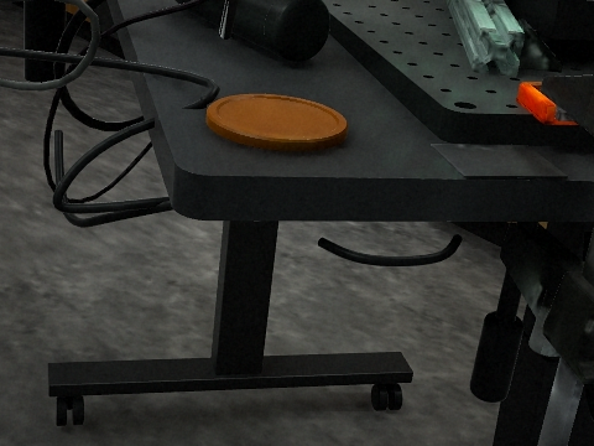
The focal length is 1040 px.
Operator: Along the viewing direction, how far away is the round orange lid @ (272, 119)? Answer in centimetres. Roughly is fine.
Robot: 50
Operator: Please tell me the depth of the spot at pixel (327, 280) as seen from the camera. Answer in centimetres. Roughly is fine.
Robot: 230
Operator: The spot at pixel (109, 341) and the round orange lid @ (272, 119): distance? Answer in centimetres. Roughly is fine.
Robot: 153
